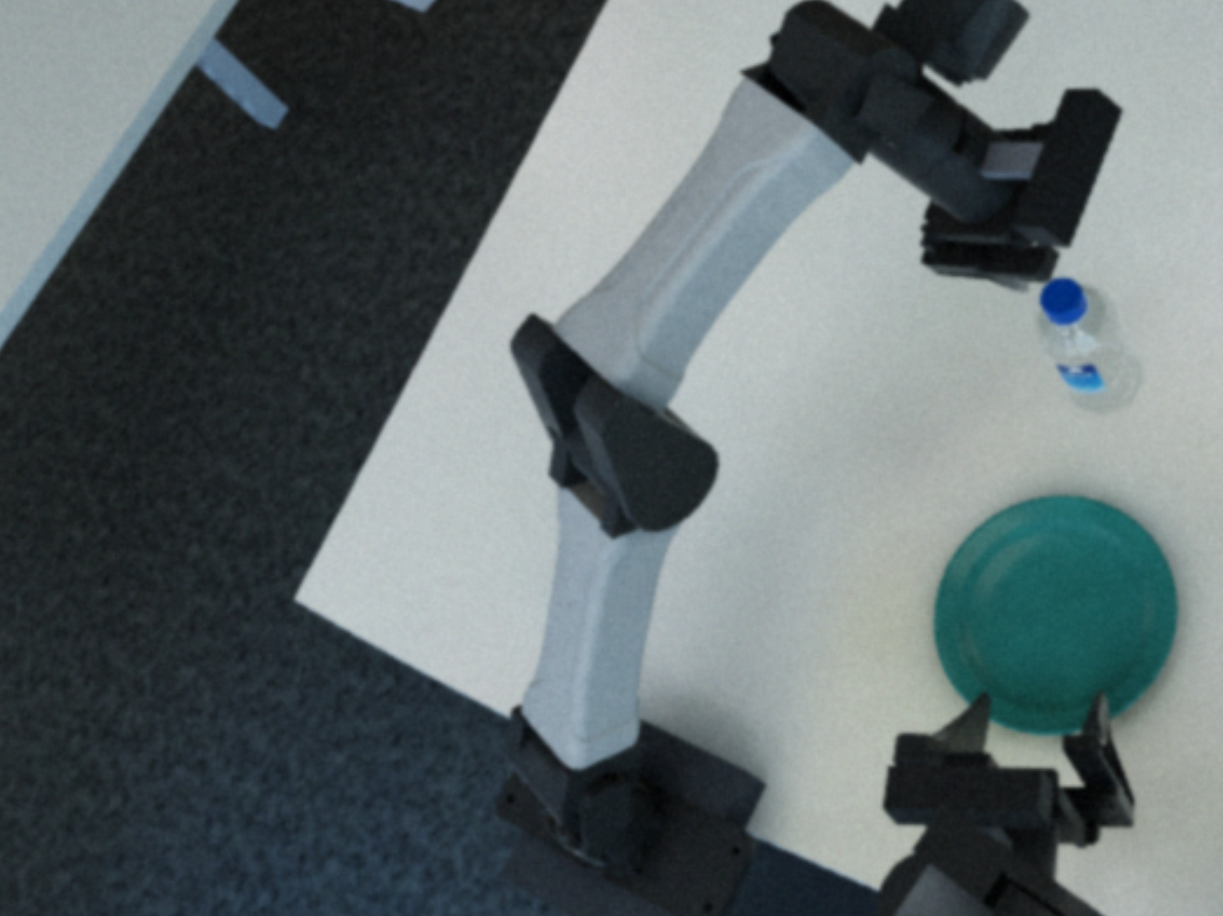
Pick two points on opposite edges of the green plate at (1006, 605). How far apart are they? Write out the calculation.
True span ≈ 16.9 cm
Opposite edges: (972, 533), (1138, 699)
Span in the image = sqrt((1138 - 972)^2 + (699 - 533)^2) = 235 px
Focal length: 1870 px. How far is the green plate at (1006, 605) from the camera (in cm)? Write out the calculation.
Distance from the camera = focal length * true span / span in the image = 1870 * 16.9 / 235 = 134.5 cm
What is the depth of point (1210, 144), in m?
1.45
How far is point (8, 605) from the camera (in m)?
2.68
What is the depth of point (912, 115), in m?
1.05
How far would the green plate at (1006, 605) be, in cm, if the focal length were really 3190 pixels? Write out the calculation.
Distance from the camera = focal length * true span / span in the image = 3190 * 16.9 / 235 = 229.4 cm
